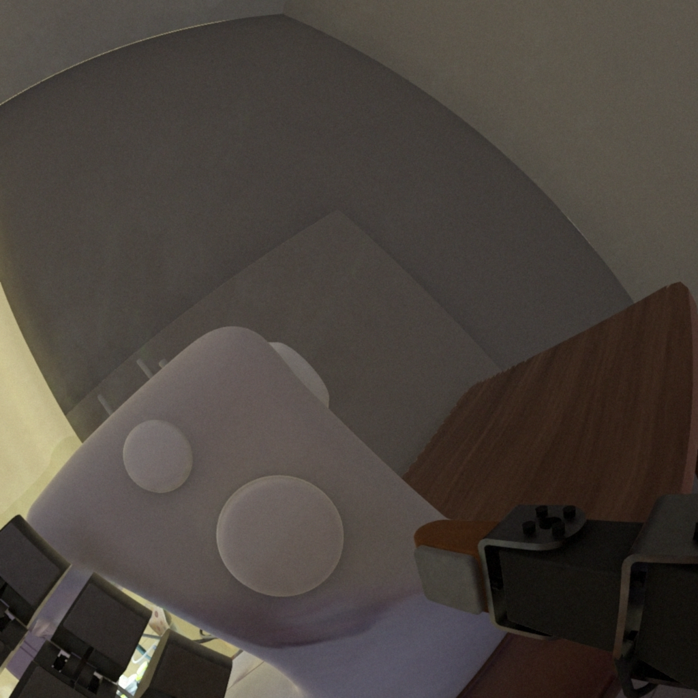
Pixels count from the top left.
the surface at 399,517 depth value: 7 inches.
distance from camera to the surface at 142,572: 5 inches.
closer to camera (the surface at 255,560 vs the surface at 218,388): The surface at 255,560.
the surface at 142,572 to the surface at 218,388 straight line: 4 inches.
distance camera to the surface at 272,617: 5 inches.
